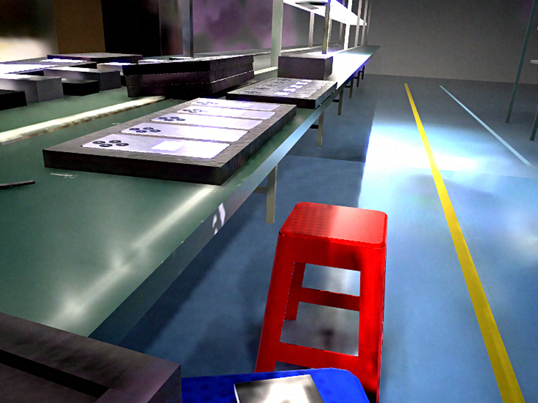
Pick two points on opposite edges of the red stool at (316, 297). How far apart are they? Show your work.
Physical size ≈ 30.7 cm
Opposite edges: (268, 289), (384, 310)
Apparent size = √((384 − 268)² + (310 − 289)²) = 118 px
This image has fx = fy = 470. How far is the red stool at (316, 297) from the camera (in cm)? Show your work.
Depth = focal length × physical size ÷ apparent size = 470 × 30.7 ÷ 118 = 122.3 cm
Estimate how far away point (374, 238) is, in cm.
120.5
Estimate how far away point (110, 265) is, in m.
0.324
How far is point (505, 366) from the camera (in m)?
1.488
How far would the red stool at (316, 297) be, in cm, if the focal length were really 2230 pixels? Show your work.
Depth = focal length × physical size ÷ apparent size = 2230 × 30.7 ÷ 118 = 580.2 cm
